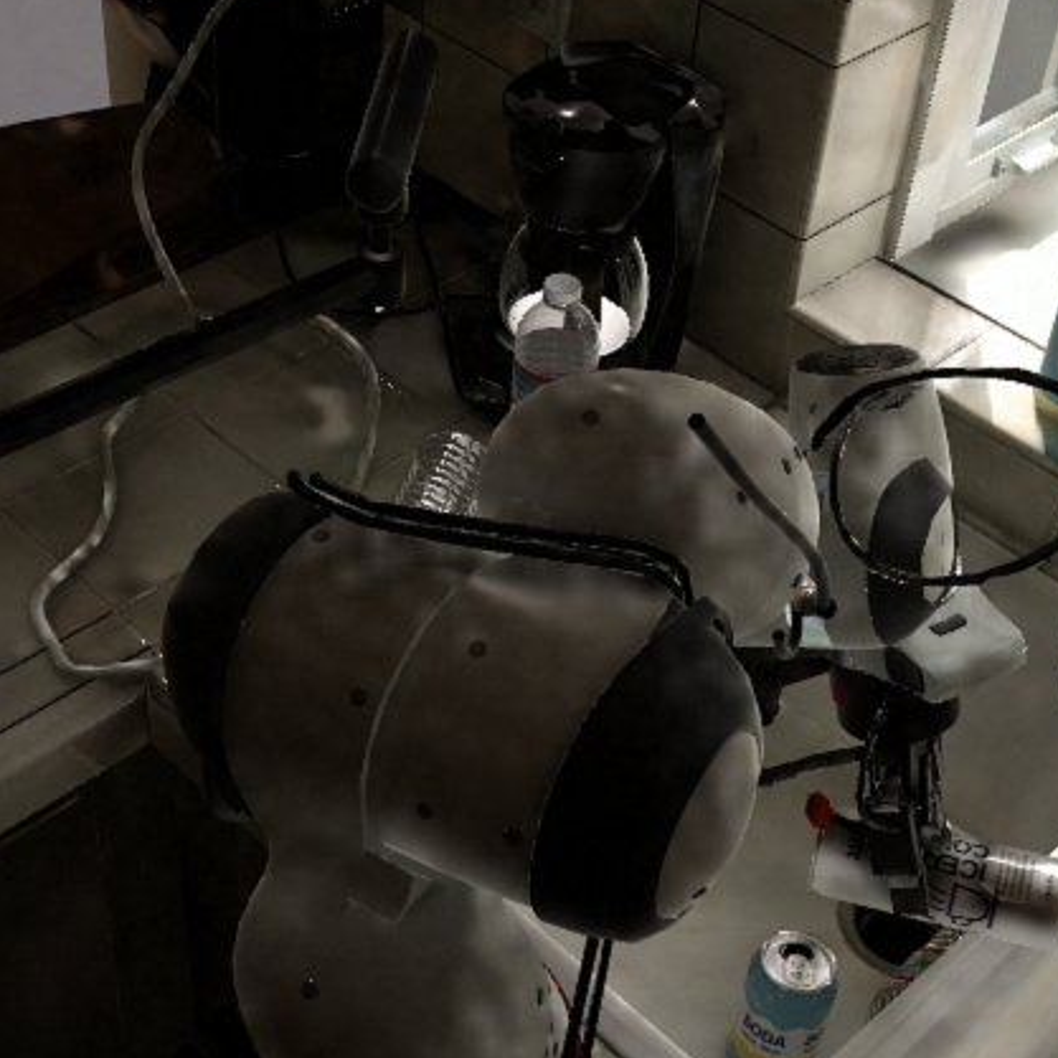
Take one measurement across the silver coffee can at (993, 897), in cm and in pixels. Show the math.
Actual span ≈ 5.7 cm
Edges: (985, 936), (1006, 845)
Apparent span = √((1006 − 985)² + (936 − 845)²) = 93 px
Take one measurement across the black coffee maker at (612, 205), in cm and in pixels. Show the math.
Actual span ≈ 15.6 cm
Edges: (520, 205), (712, 205)
Apparent span = 712 − 520 = 192 px
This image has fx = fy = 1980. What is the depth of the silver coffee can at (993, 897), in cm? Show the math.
Depth = focal length × actual span / apparent span = 1980 × 5.7 / 93 = 121.4 cm
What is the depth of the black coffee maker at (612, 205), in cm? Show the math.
Depth = focal length × actual span / apparent span = 1980 × 15.6 / 192 = 160.9 cm
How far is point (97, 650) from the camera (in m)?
1.41
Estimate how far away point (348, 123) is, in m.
1.84
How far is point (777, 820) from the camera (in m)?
1.68
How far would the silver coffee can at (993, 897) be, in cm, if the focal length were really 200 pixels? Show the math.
Depth = focal length × actual span / apparent span = 200 × 5.7 / 93 = 12.3 cm
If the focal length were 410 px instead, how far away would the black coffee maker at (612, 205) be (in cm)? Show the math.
Depth = focal length × actual span / apparent span = 410 × 15.6 / 192 = 33.3 cm
